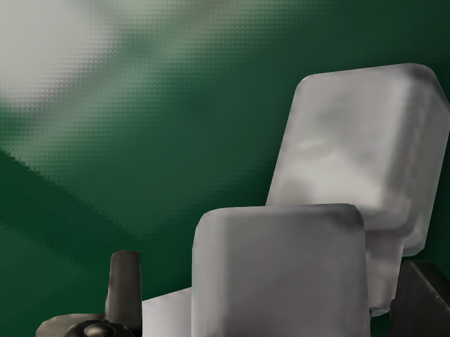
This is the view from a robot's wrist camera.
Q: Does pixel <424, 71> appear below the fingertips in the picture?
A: No.
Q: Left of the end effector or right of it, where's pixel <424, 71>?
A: It's right for pixel <424, 71>.
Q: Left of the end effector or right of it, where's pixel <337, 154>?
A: It's right for pixel <337, 154>.
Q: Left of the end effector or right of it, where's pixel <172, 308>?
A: It's left for pixel <172, 308>.
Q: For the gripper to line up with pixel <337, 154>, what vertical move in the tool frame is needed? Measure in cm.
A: A correction of 2.1 cm up.
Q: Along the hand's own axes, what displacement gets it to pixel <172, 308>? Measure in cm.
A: It's 2.0 cm left, 2.1 cm down and 2.9 cm forward in the gripper's frame.
